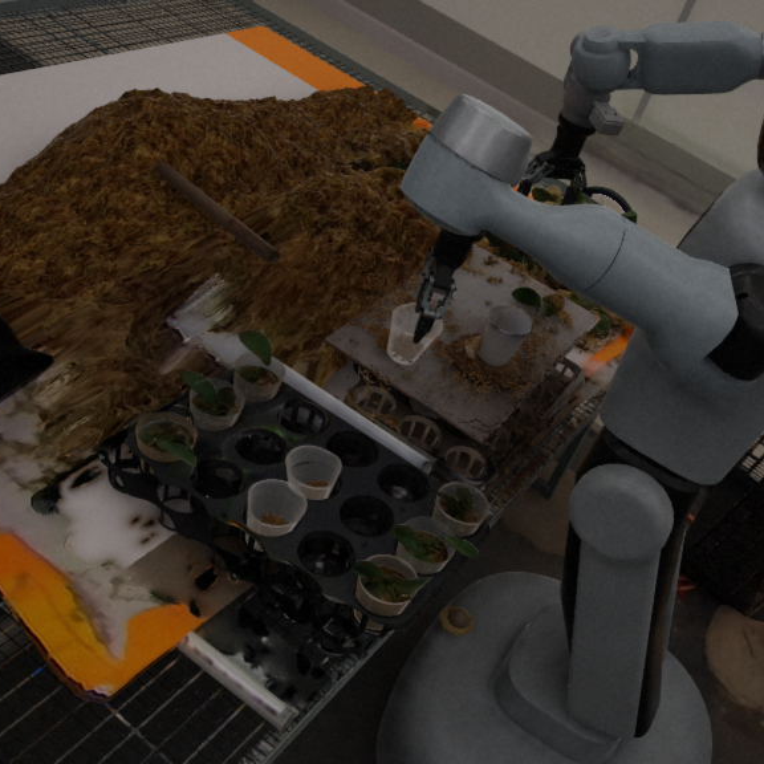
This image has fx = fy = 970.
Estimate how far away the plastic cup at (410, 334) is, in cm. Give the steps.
Actual size ~ 7.0 cm
Opposite edges: (391, 317), (426, 348)
Size in pixels = sqrt((426 - 391)**2 + (348 - 317)**2) = 47 px
Distance from the camera = focal length * actual size / size in pixels = 970 * 7.0 / 47 = 144.5 cm
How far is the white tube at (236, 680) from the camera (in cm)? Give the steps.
Actual size ~ 16.4 cm
Opposite edges: (183, 638), (288, 722)
Size in pixels = sqrt((288 - 183)**2 + (722 - 638)**2) = 134 px
Distance from the camera = focal length * actual size / size in pixels = 970 * 16.4 / 134 = 118.7 cm
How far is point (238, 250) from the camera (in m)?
1.526
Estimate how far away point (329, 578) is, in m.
1.195
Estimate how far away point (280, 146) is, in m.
1.853
